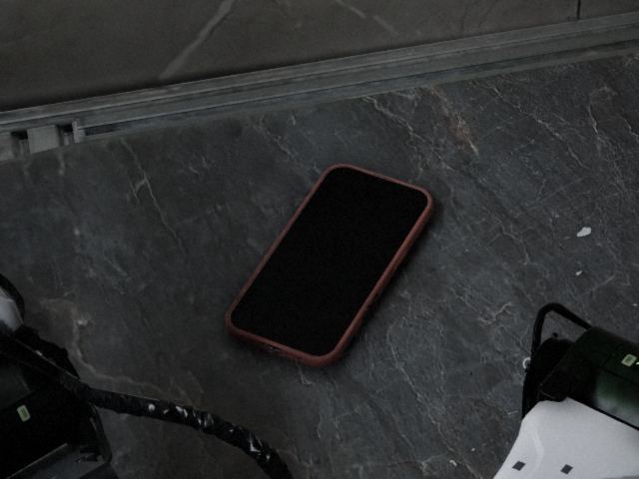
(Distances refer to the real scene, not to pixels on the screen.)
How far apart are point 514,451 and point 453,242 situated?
1.588 feet

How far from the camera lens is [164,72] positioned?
152.2 centimetres

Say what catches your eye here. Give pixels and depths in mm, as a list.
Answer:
- pink phone case [249, 340]: 1305 mm
- dark phone [350, 215]: 1363 mm

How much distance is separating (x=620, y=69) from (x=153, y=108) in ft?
1.02

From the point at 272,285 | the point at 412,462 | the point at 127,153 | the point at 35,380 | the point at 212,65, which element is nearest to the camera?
the point at 35,380

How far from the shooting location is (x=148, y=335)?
132.0cm

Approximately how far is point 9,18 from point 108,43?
0.233 feet

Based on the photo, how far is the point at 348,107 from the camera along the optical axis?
144.4 cm

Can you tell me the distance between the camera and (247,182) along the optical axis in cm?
140.2

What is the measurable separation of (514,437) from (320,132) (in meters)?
0.27

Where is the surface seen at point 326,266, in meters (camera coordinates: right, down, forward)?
(0.005, 0.017, 1.336)

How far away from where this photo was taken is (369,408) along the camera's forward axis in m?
1.27

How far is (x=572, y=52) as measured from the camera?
1.50 metres

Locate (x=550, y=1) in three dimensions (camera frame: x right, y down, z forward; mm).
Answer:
(161, -166, 1537)

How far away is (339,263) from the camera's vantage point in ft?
4.39

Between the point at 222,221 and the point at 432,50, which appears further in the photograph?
the point at 432,50

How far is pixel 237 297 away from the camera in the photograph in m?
1.32

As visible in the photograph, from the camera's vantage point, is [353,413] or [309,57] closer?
[353,413]
